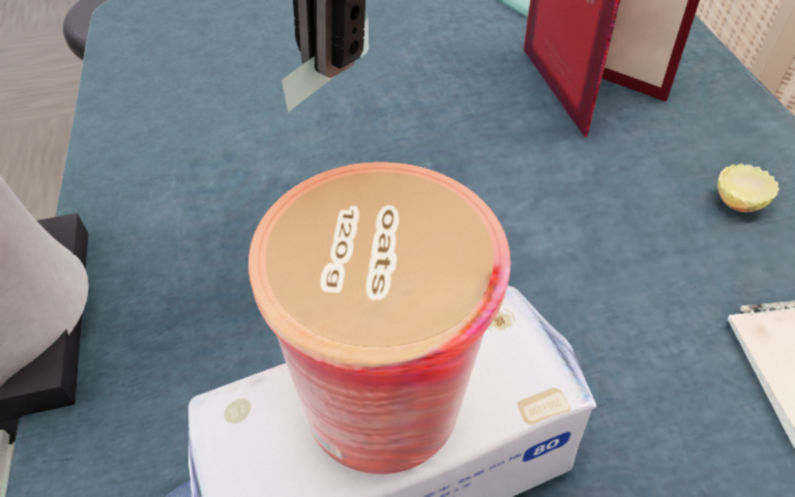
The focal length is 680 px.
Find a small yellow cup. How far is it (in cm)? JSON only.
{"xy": [754, 197], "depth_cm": 59.0}
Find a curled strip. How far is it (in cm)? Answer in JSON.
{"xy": [295, 88], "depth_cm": 30.2}
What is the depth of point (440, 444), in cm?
34.2
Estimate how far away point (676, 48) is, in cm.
64.5
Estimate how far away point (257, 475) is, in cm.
34.2
